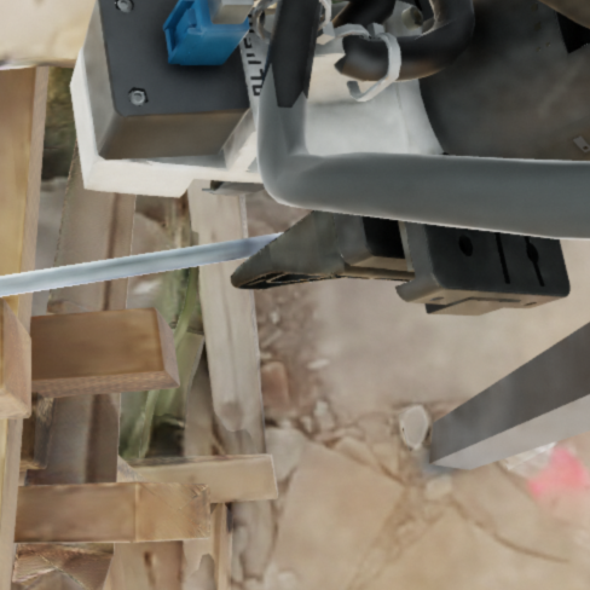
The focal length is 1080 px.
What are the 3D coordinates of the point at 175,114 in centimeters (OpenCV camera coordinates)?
(-2.5, -3.7, 22.4)

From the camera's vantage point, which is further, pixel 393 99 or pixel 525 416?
pixel 525 416

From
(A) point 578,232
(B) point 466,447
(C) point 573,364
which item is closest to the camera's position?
(A) point 578,232

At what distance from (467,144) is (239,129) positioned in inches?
2.47

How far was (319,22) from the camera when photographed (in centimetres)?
22.6

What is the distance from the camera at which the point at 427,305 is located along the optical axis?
291mm

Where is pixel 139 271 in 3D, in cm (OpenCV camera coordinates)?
(-5.3, -0.8, 37.0)

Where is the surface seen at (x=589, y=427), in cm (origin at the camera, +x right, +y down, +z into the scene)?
(22.8, 10.3, 84.8)

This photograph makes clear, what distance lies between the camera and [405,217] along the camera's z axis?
15.5 centimetres

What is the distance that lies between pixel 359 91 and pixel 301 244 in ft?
0.212

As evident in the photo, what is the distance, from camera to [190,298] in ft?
3.953

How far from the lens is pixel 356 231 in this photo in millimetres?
282

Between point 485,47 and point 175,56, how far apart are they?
0.081 metres

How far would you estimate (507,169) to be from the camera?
0.474 ft

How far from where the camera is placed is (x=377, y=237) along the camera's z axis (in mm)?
284

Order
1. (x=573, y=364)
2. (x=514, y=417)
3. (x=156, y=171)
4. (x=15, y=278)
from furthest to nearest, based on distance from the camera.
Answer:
(x=514, y=417) > (x=573, y=364) > (x=15, y=278) > (x=156, y=171)

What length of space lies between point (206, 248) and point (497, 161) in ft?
0.760

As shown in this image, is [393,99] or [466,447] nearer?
[393,99]

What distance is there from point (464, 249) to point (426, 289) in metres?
0.019

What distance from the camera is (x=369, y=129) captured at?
26.3 centimetres

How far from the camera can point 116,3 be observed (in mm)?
226

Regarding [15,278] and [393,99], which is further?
[15,278]

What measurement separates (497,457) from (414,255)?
92.2 centimetres
